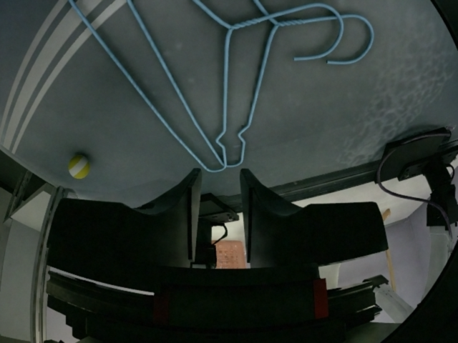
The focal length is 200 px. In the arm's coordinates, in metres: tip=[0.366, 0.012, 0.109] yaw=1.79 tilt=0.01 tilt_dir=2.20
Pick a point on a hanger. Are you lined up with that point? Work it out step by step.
Hanger: pixel (250, 21)
Spot straight below the gripper: (221, 85)
Gap right in the image ~ 0.025 m
Gap up in the image ~ 0.075 m
Image right, in the arm's axes = (cos(yaw), sin(yaw)) = (cos(1.79), sin(1.79)) = (-0.217, 0.976)
Image up, in the arm's axes = (-sin(yaw), cos(yaw)) = (-0.976, -0.217)
Move = gap right * image right + gap up * image up = 0.025 * (-0.217, 0.976) + 0.075 * (-0.976, -0.217) = (-0.079, 0.008) m
Target = tip + move = (0.366, 0.012) + (-0.079, 0.008) = (0.287, 0.020) m
Distance to move = sqrt((-0.079)**2 + 0.008**2) = 0.079 m
Lined up (within 0.02 m)? 0.079 >= 0.02, so no
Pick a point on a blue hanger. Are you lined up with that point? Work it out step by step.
Blue hanger: pixel (263, 64)
Spot straight below the gripper: (221, 85)
Gap right in the image ~ 0.042 m
Gap up in the image ~ 0.031 m
Image right, in the arm's axes = (cos(yaw), sin(yaw)) = (cos(1.79), sin(1.79)) = (-0.217, 0.976)
Image up, in the arm's axes = (-sin(yaw), cos(yaw)) = (-0.976, -0.217)
Move = gap right * image right + gap up * image up = 0.042 * (-0.217, 0.976) + 0.031 * (-0.976, -0.217) = (-0.039, 0.034) m
Target = tip + move = (0.366, 0.012) + (-0.039, 0.034) = (0.327, 0.046) m
Distance to move = sqrt((-0.039)**2 + 0.034**2) = 0.052 m
Lined up (within 0.02 m)? 0.052 >= 0.02, so no
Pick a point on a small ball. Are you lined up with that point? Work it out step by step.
Small ball: pixel (83, 166)
Spot straight below the gripper: (221, 85)
Gap right in the image ~ -0.236 m
Gap up in the image ~ -0.113 m
Image right, in the arm's axes = (cos(yaw), sin(yaw)) = (cos(1.79), sin(1.79)) = (-0.217, 0.976)
Image up, in the arm's axes = (-sin(yaw), cos(yaw)) = (-0.976, -0.217)
Move = gap right * image right + gap up * image up = -0.236 * (-0.217, 0.976) + (-0.113) * (-0.976, -0.217) = (0.161, -0.206) m
Target = tip + move = (0.366, 0.012) + (0.161, -0.206) = (0.527, -0.194) m
Distance to move = sqrt(0.161**2 + (-0.206)**2) = 0.261 m
Lined up (within 0.02 m)? 0.261 >= 0.02, so no
